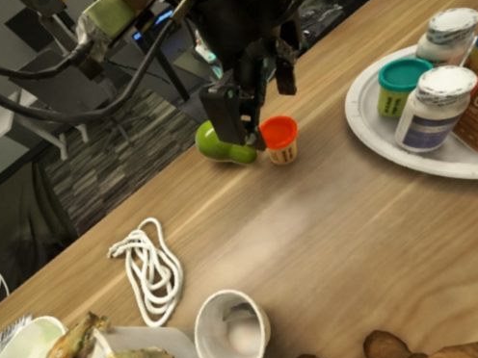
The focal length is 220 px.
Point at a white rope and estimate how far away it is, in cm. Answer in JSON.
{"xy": [176, 270], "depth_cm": 28.3}
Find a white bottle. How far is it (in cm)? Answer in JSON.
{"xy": [416, 121], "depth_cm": 22.3}
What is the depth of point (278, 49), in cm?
19.7
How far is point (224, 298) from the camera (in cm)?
21.0
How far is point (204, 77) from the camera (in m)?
0.789
